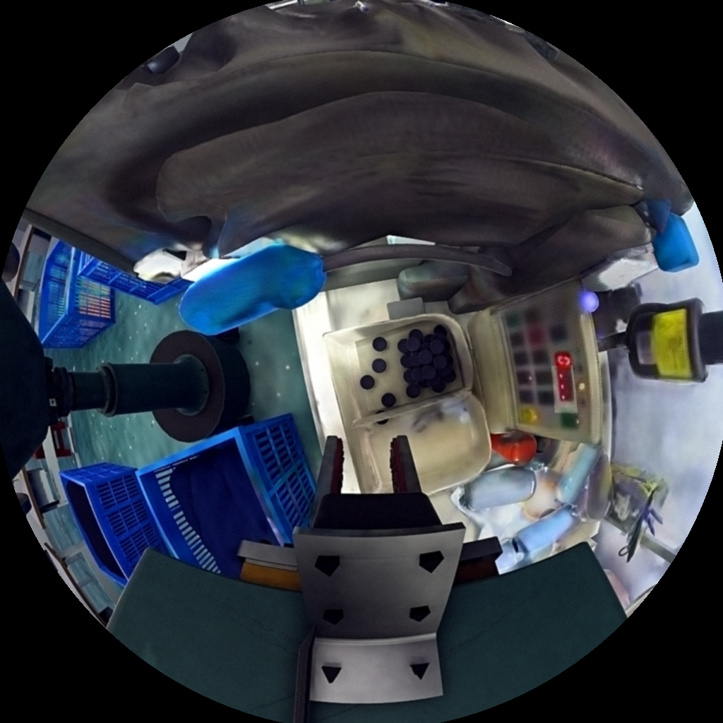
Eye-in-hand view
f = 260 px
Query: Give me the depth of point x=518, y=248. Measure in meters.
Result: 0.131 m
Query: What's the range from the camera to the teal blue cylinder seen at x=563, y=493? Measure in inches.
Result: 11.3 in
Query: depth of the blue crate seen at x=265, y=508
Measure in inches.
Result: 24.0 in
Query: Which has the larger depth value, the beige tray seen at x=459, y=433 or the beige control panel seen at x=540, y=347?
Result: the beige tray
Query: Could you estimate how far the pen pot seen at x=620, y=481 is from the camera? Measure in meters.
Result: 0.257 m
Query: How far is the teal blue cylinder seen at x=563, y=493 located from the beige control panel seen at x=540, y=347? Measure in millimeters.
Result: 338 mm
